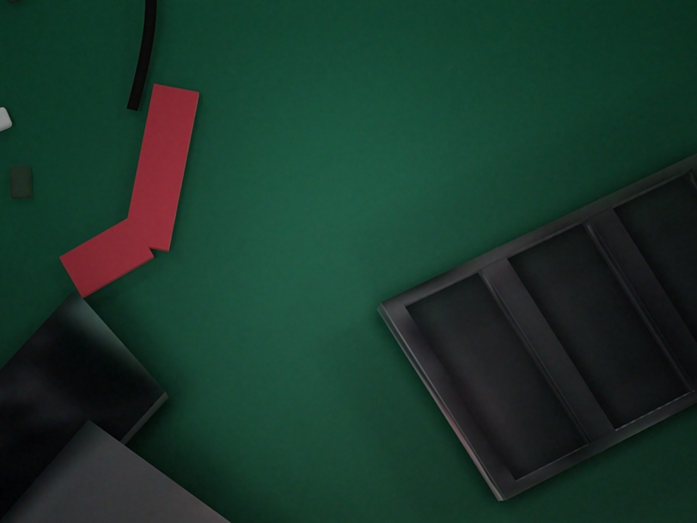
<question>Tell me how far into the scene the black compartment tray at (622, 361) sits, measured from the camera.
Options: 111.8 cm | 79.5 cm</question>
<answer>111.8 cm</answer>
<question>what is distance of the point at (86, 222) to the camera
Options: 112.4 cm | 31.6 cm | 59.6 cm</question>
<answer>112.4 cm</answer>
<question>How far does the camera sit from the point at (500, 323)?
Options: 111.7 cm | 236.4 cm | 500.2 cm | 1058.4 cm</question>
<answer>111.7 cm</answer>
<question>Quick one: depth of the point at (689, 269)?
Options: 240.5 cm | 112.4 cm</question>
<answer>112.4 cm</answer>
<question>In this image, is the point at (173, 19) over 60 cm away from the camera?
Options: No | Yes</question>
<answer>Yes</answer>
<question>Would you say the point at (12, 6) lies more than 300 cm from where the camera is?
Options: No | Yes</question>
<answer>No</answer>
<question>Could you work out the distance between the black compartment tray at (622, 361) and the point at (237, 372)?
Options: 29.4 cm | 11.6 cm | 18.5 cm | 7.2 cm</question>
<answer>18.5 cm</answer>
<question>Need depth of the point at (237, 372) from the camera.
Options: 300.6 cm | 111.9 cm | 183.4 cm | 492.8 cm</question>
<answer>111.9 cm</answer>
